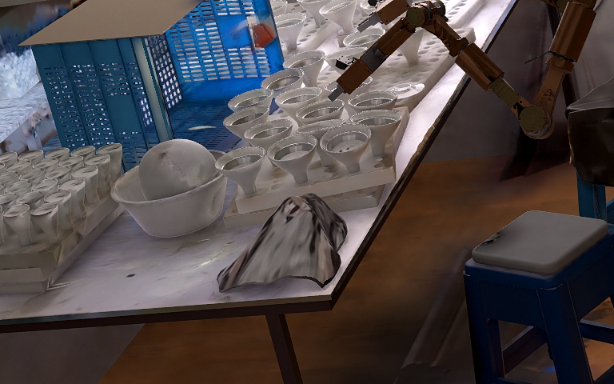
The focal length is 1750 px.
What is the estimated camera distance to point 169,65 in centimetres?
492.3

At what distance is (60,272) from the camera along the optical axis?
4.024 meters

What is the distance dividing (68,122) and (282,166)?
2.472 feet

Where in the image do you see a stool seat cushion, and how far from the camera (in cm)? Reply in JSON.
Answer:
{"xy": [560, 238], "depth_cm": 419.3}

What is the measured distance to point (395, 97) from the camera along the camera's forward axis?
13.664ft

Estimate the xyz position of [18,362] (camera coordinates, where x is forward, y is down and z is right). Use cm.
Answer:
(480.2, 46.8, -79.3)

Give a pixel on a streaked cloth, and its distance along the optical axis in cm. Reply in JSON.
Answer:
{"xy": [299, 237], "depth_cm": 369.1}

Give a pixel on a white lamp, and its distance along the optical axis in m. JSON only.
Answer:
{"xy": [285, 26], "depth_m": 5.137}

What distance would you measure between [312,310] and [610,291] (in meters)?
0.930

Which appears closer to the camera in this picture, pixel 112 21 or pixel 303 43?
pixel 112 21

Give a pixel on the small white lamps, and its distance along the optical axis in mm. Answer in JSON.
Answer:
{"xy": [69, 181], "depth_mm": 4049}

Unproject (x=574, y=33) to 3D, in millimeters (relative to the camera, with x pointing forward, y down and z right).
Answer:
(3722, -339, 570)

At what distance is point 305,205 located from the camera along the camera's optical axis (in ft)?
12.446

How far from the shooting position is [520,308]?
13.700 feet

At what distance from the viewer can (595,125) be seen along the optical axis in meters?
4.793

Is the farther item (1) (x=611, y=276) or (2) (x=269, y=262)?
(1) (x=611, y=276)

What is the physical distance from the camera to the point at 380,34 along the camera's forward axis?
15.717 feet

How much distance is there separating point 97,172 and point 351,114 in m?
0.655

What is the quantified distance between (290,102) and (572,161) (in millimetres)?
972

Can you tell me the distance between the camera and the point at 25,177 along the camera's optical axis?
4.144 m

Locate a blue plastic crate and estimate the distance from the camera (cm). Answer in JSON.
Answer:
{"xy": [118, 34], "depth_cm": 426.0}

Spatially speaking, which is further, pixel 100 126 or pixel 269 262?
pixel 100 126
